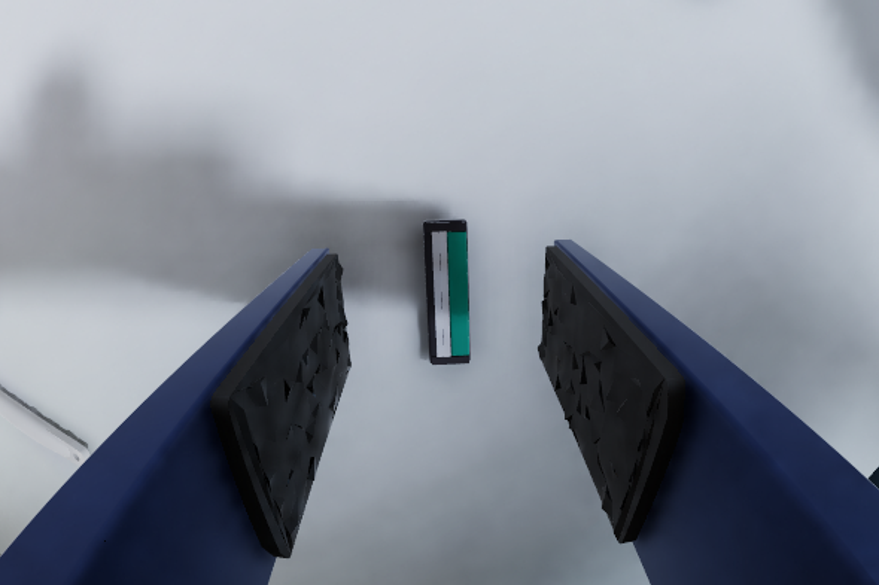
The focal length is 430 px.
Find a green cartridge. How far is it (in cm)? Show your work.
Location: (447, 267)
Edges: (445, 219), (449, 364)
Span in pixels = sqrt((449 - 445)^2 + (364 - 219)^2) = 145 px
Actual span ≈ 3.8 cm
Depth = focal length * actual span / span in pixels = 430 * 3.8 / 145 = 11.3 cm
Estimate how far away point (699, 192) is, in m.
0.110
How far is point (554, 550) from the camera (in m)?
0.133
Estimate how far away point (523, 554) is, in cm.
13.3
